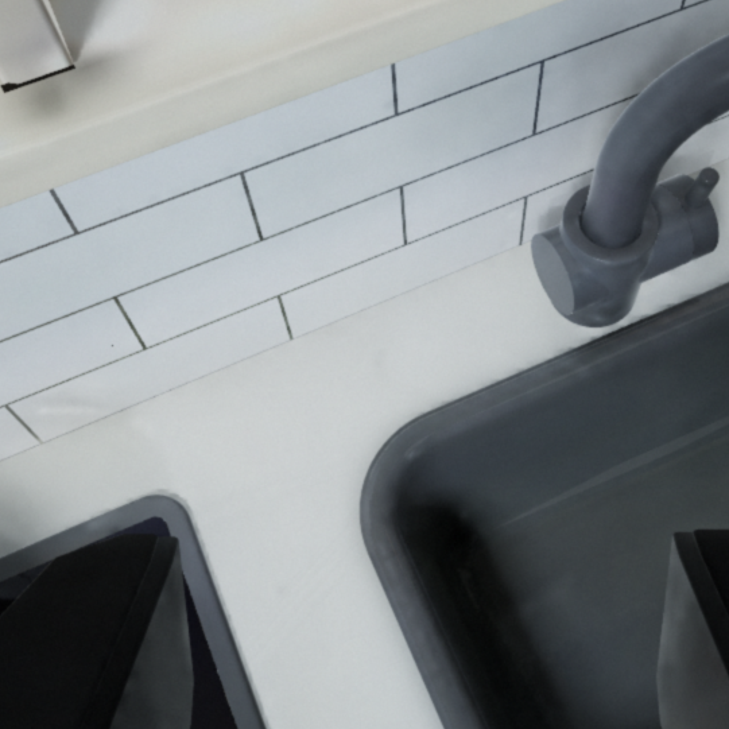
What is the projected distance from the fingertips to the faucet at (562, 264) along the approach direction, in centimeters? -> 24.8 centimeters.
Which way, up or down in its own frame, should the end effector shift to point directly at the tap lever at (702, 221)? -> Down.
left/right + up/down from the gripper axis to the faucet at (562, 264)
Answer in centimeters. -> Right 4.6 centimeters; down 5.9 centimeters.
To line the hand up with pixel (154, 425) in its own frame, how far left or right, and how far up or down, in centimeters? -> Left 10.2 centimeters; down 12.0 centimeters.
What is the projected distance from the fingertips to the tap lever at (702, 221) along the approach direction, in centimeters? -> 26.5 centimeters.
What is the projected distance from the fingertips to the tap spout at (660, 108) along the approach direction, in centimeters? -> 20.9 centimeters.
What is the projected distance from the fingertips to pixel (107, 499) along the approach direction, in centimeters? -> 22.0 centimeters.
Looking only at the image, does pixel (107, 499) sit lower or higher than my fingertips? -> Higher.
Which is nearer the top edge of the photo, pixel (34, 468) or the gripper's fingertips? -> Pixel (34, 468).
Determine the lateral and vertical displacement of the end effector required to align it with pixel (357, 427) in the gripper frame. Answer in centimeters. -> Left 2.7 centimeters; down 12.0 centimeters.
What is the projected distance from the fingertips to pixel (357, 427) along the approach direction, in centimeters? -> 24.0 centimeters.
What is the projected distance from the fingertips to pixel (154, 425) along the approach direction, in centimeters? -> 24.2 centimeters.
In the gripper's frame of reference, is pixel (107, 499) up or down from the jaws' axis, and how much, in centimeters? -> Down 13.8 centimeters.
